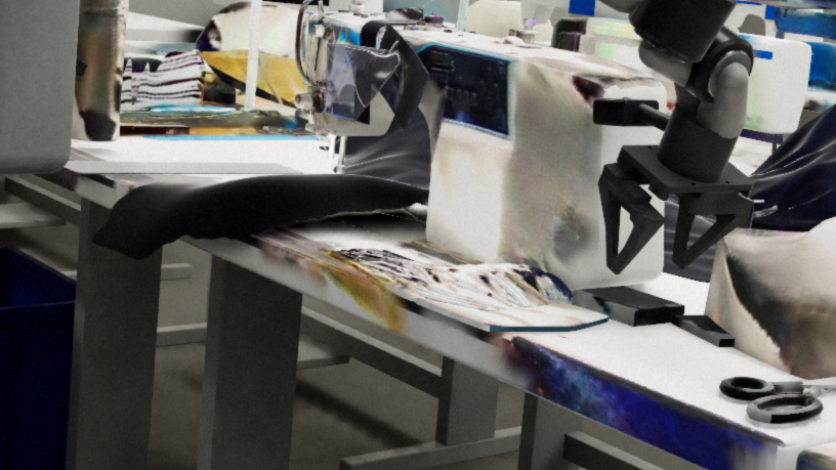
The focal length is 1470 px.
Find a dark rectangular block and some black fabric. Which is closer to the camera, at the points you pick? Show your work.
Dark rectangular block: pixel (624, 298), depth: about 125.9 cm
Black fabric: pixel (275, 200), depth: about 147.6 cm
Depths: 125.9 < 147.6
Answer: dark rectangular block
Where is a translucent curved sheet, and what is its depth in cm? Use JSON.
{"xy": [349, 77], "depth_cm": 157.0}
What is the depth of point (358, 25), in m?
1.62
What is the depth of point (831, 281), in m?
1.12
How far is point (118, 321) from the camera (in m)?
2.37
